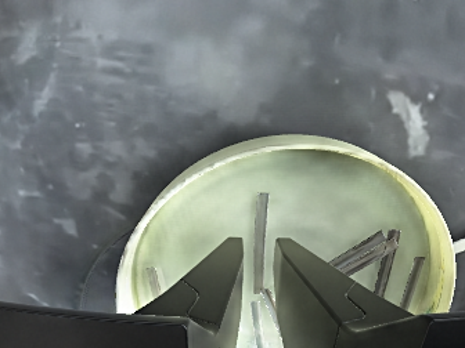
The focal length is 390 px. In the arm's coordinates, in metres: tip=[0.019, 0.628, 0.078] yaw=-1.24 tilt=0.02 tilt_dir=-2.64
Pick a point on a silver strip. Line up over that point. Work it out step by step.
Silver strip: pixel (259, 285)
Going straight down, the gripper lands at: (256, 241)
Error right in the picture ~ 0.002 m
Error up in the picture ~ -0.016 m
Picture right, in the arm's axes = (cos(yaw), sin(yaw)) = (cos(-1.24), sin(-1.24)) = (0.325, -0.946)
Picture up, in the arm's axes = (-sin(yaw), cos(yaw)) = (0.946, 0.325)
Move = error right * picture right + error up * picture up = 0.002 * (0.325, -0.946) + (-0.016) * (0.946, 0.325) = (-0.014, -0.007) m
New position = tip + move = (0.019, 0.628) + (-0.014, -0.007) = (0.005, 0.621) m
Distance to move = sqrt((-0.014)**2 + (-0.007)**2) = 0.016 m
Lined up to begin with (within 0.02 m)? 0.016 < 0.02, so yes
